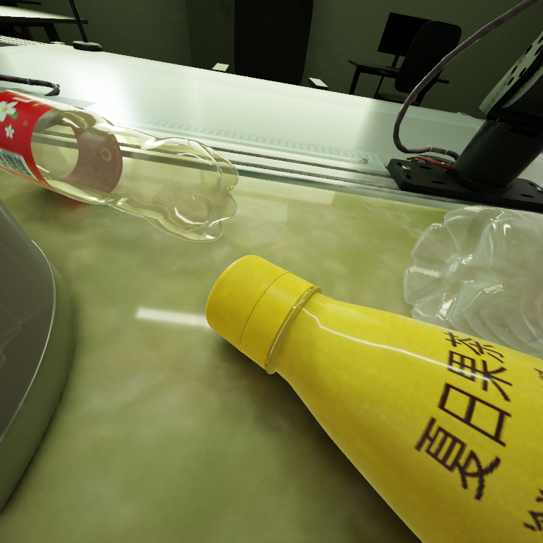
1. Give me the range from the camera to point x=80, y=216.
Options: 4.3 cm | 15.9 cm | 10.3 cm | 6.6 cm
15.9 cm
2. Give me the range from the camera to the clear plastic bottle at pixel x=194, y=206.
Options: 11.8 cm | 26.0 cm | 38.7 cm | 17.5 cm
11.8 cm
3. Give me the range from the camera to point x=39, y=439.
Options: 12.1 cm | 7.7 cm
7.7 cm
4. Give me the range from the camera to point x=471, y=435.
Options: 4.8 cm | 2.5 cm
4.8 cm
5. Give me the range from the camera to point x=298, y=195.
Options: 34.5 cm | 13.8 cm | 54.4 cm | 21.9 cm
21.9 cm
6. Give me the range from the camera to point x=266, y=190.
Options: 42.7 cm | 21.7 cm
21.7 cm
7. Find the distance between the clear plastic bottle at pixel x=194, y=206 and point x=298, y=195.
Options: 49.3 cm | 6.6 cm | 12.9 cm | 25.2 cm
12.9 cm
